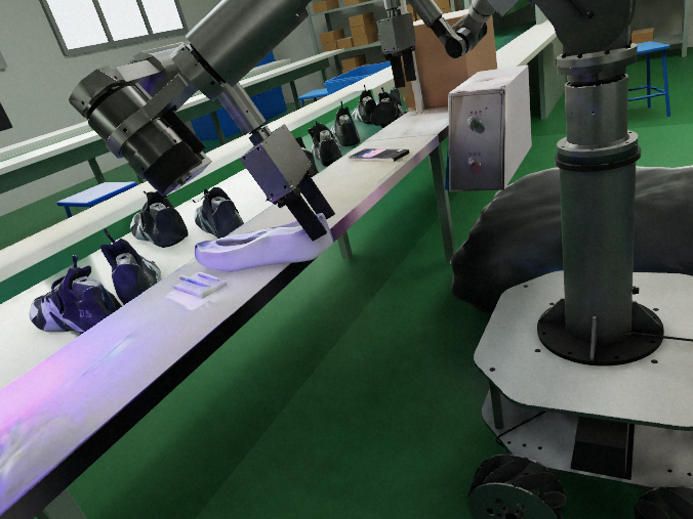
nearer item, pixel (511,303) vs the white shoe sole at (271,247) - the white shoe sole at (271,247)
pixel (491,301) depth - 1.70 metres
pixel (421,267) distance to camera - 2.27 metres
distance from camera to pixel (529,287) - 1.32 metres
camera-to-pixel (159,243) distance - 1.28 metres
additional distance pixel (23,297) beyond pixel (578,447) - 0.23 metres
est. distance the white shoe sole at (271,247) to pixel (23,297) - 0.63 metres
